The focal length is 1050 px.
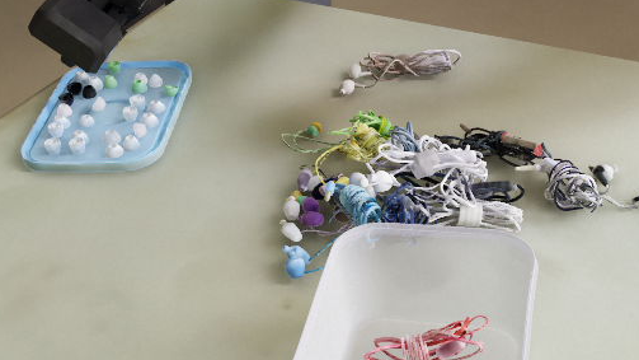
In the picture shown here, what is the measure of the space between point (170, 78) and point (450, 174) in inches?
11.84

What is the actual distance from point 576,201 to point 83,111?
1.380 ft

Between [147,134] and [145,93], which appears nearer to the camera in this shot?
[147,134]

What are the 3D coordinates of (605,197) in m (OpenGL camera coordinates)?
(0.195, -0.012, -0.724)

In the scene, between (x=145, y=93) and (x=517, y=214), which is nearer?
(x=517, y=214)

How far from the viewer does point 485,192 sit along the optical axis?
731 mm

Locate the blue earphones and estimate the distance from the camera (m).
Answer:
[360,207], 0.686 m

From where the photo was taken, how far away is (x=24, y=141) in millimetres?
856

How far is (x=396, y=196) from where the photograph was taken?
700 millimetres

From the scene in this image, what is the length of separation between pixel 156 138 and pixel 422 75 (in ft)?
0.764

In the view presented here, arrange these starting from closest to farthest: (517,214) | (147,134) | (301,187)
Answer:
(517,214) → (301,187) → (147,134)

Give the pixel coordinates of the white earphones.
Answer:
(470, 215)

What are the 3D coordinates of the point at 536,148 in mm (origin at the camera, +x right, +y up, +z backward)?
(154, 23, -752)

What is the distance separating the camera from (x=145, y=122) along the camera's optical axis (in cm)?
86.2

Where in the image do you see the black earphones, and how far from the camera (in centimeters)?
(502,140), 78.2 centimeters

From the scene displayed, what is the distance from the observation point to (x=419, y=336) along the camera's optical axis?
604mm

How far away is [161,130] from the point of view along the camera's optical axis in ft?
2.818

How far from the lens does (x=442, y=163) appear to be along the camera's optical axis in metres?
0.725

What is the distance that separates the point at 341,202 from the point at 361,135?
7.9cm

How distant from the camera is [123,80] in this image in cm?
93.6
